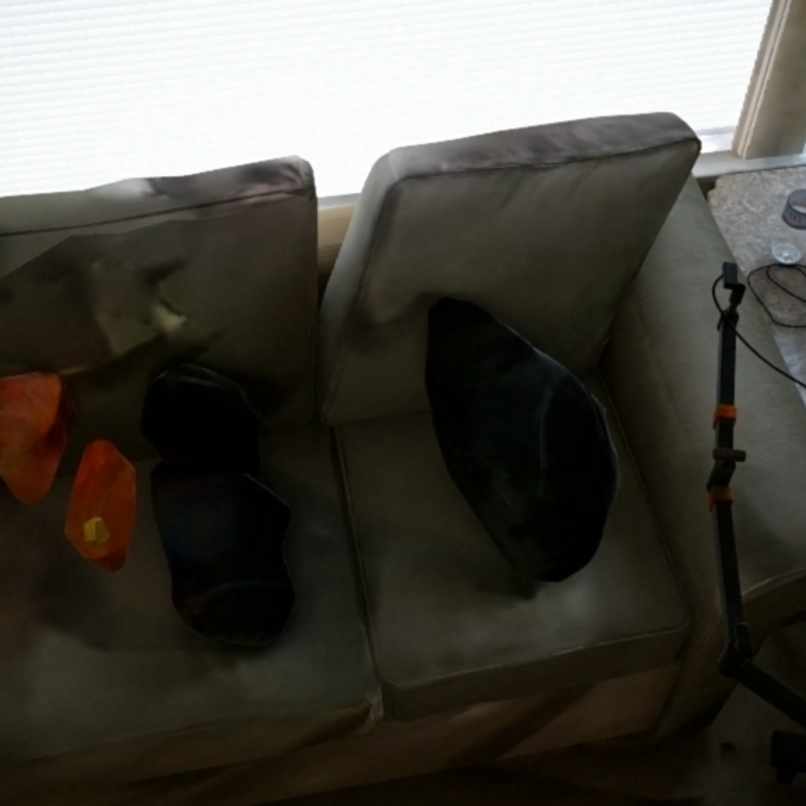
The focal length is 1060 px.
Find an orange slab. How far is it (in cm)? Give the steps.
Position in the image: (109, 508)
Opposite edges: (91, 562), (116, 449)
Apparent size = sqrt((116 - 91)^2 + (562 - 449)^2) = 116 px
Real size: about 17.5 cm
Distance from the camera = focal length * real size / apparent size = 1060 * 17.5 / 116 = 159.9 cm
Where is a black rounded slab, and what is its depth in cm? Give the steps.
Position in the image: (248, 595)
Opposite edges: (219, 474), (227, 640)
Apparent size = sqrt((227 - 219)^2 + (640 - 474)^2) = 166 px
Real size: about 26.2 cm
Distance from the camera = focal length * real size / apparent size = 1060 * 26.2 / 166 = 167.3 cm
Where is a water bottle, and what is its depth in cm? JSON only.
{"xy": [796, 214], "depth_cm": 192.4}
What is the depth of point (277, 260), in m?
1.685
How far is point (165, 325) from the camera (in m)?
1.675
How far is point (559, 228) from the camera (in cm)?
172.2
